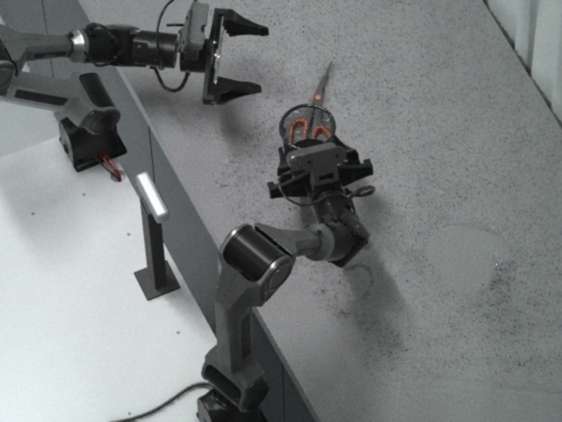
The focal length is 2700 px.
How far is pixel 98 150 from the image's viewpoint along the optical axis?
179.42 inches

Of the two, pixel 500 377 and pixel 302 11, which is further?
pixel 302 11

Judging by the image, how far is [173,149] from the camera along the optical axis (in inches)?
176.23

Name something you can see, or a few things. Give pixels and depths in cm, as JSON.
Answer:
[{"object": "black mesh container", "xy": [304, 144], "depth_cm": 439.9}]

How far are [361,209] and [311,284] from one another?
0.165 m

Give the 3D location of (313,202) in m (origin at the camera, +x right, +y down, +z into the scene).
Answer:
(0.052, -0.013, 4.222)

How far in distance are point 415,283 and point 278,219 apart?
9.95 inches

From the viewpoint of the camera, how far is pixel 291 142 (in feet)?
14.392

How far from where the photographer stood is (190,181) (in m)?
4.440

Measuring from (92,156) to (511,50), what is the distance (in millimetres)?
732

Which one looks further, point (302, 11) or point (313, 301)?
point (302, 11)

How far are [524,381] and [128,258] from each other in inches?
27.92

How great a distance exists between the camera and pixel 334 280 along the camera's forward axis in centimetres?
433.0

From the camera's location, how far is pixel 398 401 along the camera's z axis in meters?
4.205

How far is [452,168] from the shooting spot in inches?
175.03

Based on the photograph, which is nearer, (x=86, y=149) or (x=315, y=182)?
(x=315, y=182)

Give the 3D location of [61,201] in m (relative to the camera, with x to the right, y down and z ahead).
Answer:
(-0.370, -0.016, 4.542)

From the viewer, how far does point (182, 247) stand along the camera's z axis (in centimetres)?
479.2
